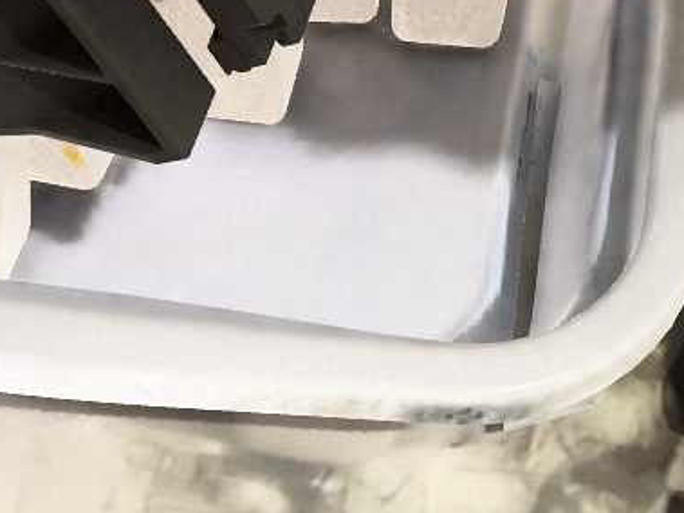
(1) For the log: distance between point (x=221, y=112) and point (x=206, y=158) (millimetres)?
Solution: 15
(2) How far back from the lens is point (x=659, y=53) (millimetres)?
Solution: 448
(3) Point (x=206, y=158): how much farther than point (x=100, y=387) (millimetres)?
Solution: 134
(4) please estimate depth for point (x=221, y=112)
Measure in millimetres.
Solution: 532
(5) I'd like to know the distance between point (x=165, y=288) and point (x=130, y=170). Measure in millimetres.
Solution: 46
